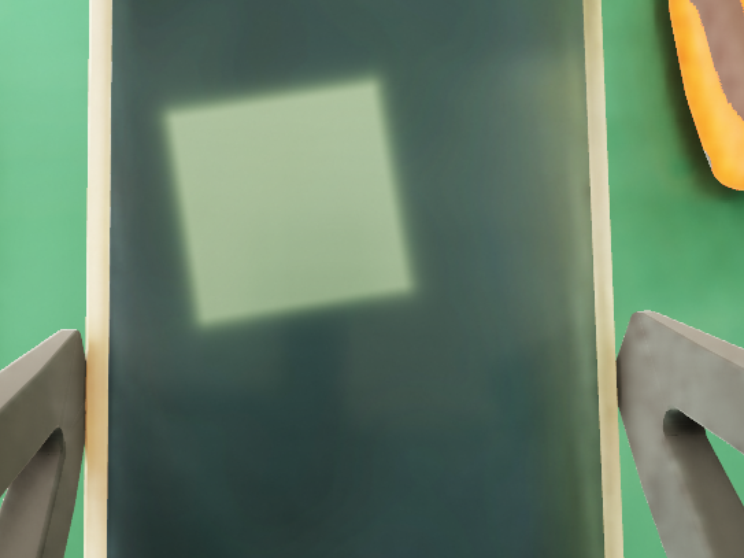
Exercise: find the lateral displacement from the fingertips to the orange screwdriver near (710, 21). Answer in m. 0.097 m to the right
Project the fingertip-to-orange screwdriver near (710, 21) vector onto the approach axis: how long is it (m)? about 0.097 m
